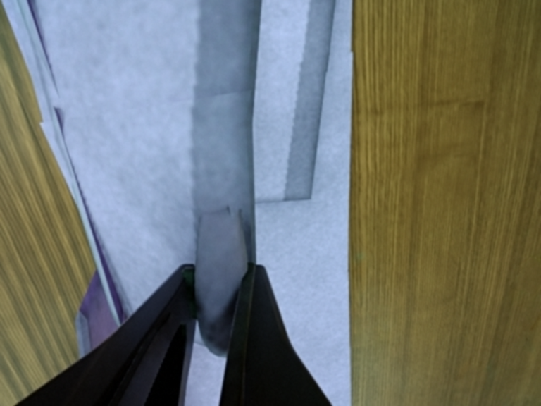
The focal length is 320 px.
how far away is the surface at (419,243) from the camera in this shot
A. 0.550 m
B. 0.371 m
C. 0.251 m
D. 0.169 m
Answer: C.
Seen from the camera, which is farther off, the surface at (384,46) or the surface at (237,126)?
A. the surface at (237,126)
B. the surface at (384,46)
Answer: B.
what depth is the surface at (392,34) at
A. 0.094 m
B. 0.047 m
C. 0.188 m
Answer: C.
